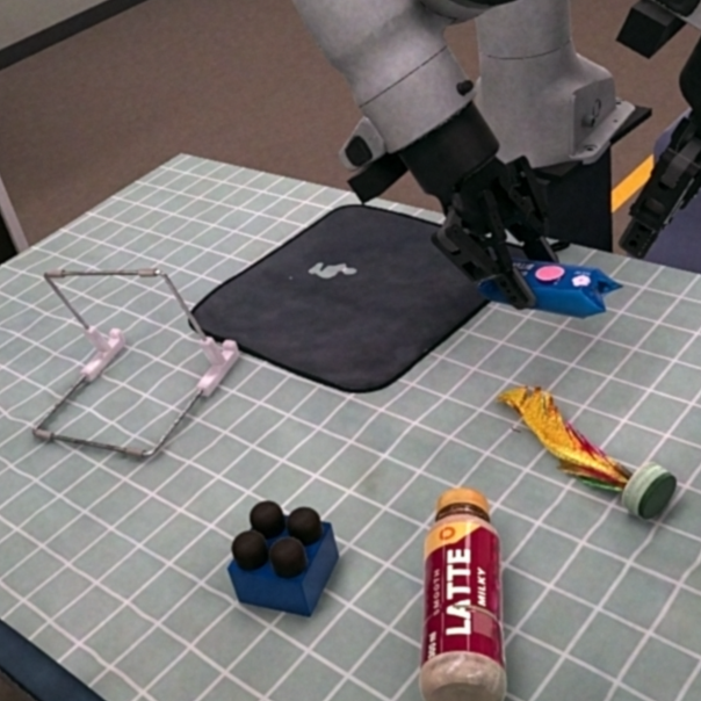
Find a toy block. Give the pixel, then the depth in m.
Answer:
(289,555), 0.725 m

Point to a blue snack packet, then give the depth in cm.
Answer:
[579, 286], 83.5 cm

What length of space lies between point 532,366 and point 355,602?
0.305 meters

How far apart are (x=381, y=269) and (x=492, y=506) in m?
0.387

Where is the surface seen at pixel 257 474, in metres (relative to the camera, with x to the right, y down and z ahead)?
(-0.082, 0.109, 0.886)

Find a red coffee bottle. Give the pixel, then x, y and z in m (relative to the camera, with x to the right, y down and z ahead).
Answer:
(470,616), at (0.078, 0.174, 0.661)

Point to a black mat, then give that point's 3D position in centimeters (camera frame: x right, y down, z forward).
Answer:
(341, 311), at (-0.9, -4.1, 106.7)

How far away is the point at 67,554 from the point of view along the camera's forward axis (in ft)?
2.775

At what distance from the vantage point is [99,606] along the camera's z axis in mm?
792

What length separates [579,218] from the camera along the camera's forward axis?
4.262ft

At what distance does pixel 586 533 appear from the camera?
2.527 ft

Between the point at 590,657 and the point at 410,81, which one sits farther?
the point at 410,81

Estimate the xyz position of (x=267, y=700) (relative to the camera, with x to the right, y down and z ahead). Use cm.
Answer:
(-5.8, 24.2, 69.9)

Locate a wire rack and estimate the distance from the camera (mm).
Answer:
(228, 358), 1013 mm

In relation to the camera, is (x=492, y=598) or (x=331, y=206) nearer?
(x=492, y=598)

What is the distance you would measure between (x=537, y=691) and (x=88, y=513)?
42.0cm

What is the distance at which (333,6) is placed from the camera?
77.8 centimetres

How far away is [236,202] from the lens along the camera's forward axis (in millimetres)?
1315

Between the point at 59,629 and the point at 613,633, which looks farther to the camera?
the point at 59,629

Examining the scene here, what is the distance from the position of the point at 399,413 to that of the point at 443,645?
0.298m

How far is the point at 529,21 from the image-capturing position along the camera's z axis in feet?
3.751

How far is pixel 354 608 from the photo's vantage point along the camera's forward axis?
0.750m
